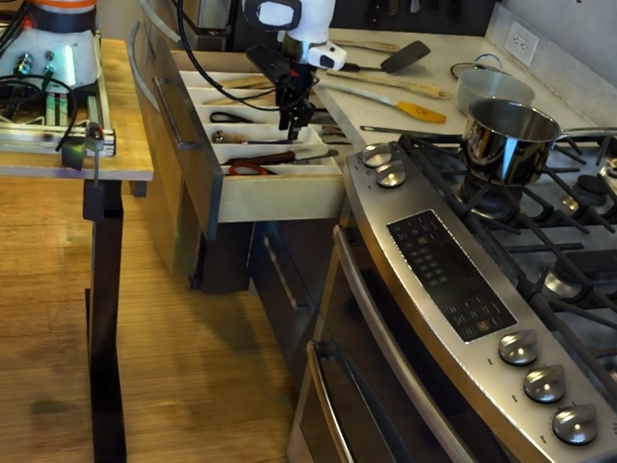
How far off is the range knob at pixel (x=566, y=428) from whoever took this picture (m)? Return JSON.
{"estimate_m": 0.97}

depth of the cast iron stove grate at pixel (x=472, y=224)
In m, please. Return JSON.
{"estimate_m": 1.32}

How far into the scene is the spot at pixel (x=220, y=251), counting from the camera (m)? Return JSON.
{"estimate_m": 2.44}

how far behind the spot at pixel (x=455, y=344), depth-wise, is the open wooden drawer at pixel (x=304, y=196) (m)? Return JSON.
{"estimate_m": 0.46}

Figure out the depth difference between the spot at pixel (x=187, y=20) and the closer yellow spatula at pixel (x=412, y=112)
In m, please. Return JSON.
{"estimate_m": 0.38}

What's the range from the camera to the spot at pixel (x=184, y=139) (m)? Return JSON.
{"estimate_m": 1.70}

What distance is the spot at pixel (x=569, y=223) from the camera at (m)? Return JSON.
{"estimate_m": 1.37}

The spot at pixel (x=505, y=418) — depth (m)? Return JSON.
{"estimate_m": 1.03}

